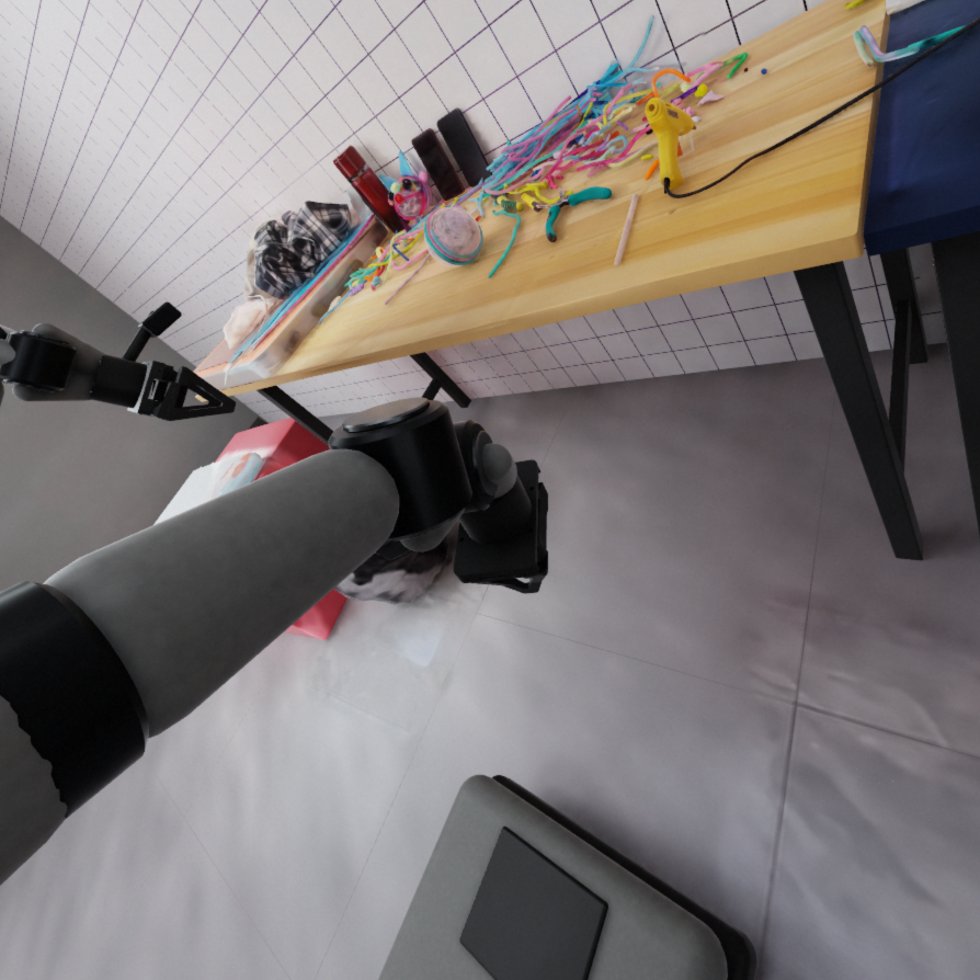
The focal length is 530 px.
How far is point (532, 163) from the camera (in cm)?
107.7
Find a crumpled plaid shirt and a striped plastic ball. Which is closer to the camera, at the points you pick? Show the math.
Crumpled plaid shirt: pixel (310, 227), depth ≈ 142.8 cm
Striped plastic ball: pixel (446, 236), depth ≈ 91.0 cm
Depths: 91.0 < 142.8
Closer to the camera: striped plastic ball
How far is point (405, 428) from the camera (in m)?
0.251
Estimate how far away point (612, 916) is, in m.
0.690
